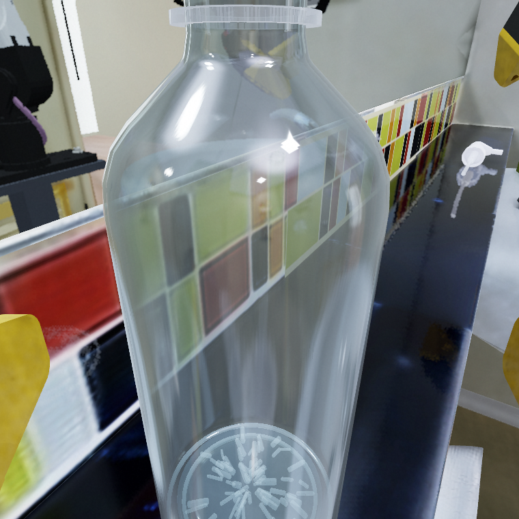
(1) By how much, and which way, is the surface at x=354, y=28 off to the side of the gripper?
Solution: The side-to-side move that centers the gripper on the surface at x=354, y=28 is 7 centimetres right.
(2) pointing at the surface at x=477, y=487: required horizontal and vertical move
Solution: The lateral and vertical move bringing the gripper in line with the surface at x=477, y=487 is 21 centimetres right and 33 centimetres down.
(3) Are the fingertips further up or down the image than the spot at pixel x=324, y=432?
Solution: The fingertips are further up in the image.
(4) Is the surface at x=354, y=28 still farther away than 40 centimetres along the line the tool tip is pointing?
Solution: No
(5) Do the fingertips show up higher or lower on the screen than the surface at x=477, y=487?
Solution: In the image, the fingertips appear higher than the surface at x=477, y=487.
